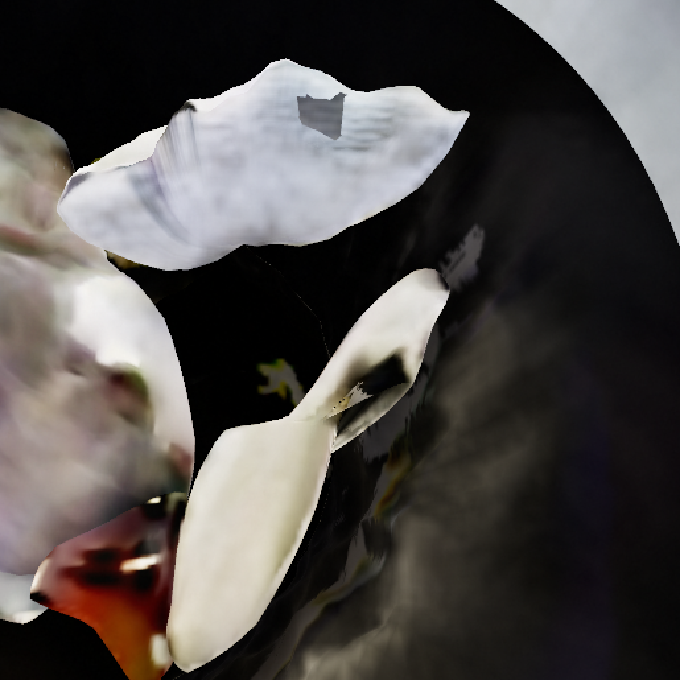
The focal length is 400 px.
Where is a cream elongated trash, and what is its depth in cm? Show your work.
Position in the image: (267, 527)
Opposite edges: (166, 639), (402, 278)
Apparent size = sqrt((402 - 166)^2 + (639 - 278)^2) = 431 px
Physical size: about 10.5 cm
Distance from the camera = focal length * physical size / apparent size = 400 * 10.5 / 431 = 9.7 cm
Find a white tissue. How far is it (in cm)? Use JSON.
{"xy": [277, 165], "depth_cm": 10.0}
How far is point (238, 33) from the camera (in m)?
0.156
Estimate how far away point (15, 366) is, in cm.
12.4
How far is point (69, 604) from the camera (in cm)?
10.2
